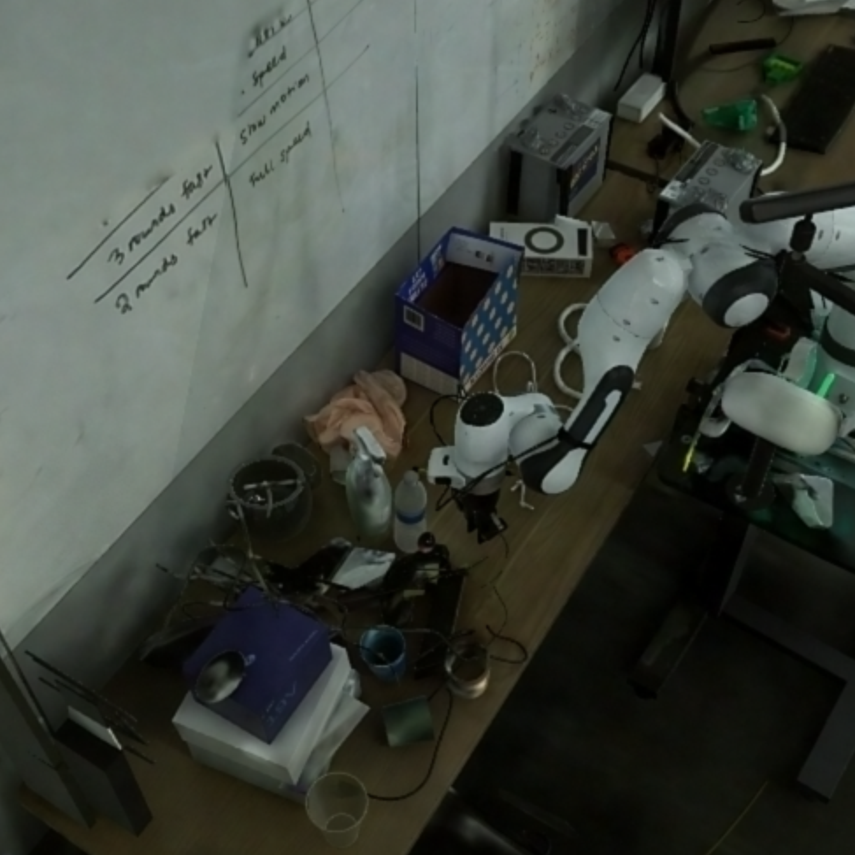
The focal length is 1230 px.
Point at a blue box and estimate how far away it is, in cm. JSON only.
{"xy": [467, 330], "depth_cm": 240.0}
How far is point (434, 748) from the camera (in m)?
2.08
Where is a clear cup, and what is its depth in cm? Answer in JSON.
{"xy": [337, 806], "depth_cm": 199.4}
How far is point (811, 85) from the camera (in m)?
3.15
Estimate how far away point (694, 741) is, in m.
2.71
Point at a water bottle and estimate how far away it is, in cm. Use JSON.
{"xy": [415, 504], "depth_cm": 220.4}
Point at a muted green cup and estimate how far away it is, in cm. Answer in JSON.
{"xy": [404, 729], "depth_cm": 202.7}
